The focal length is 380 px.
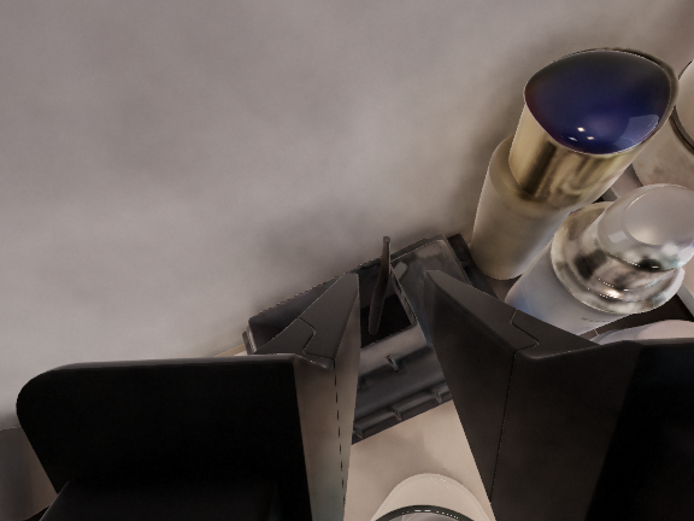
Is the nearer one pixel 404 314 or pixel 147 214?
pixel 147 214

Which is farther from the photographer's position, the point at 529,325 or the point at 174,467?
the point at 529,325

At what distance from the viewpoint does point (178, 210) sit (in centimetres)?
14.2

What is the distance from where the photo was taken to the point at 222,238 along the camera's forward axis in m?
0.169

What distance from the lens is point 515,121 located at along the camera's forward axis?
0.556 feet

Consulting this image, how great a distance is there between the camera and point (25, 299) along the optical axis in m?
0.158

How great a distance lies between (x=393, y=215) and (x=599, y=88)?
11.2 centimetres

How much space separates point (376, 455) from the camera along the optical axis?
0.826 feet

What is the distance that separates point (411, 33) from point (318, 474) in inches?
4.46

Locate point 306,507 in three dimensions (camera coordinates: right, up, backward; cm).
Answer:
(-0.5, -3.0, -4.6)

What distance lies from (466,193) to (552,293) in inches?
3.17

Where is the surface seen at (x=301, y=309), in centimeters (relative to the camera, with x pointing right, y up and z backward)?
(-2.0, -2.2, -16.9)

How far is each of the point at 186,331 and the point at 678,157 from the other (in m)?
0.275

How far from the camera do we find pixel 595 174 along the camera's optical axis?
138 millimetres

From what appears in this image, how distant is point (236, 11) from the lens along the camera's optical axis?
0.284 feet

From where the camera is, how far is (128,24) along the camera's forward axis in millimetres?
82

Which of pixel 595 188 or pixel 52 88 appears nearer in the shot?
pixel 52 88
